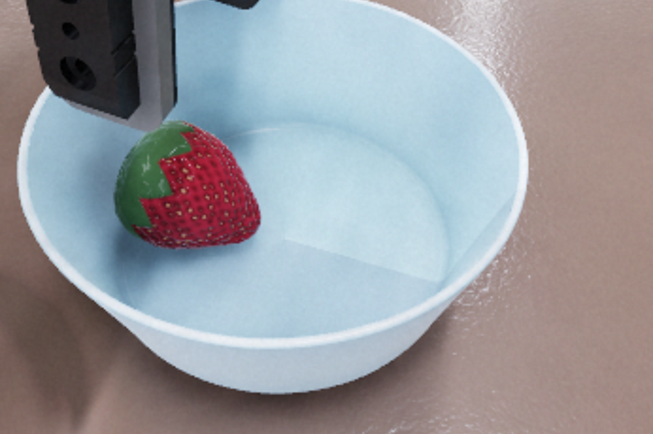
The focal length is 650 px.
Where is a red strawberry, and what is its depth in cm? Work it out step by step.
Position in the image: (197, 170)
Endpoints: (115, 184), (248, 184)
Size in the image = 248 − 115 = 133 px
True size ≈ 3.4 cm
Distance = focal length × true size / size in the image = 650 × 3.4 / 133 = 16.6 cm
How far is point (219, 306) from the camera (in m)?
0.17
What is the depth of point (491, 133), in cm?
16.8
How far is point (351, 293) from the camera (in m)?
0.18
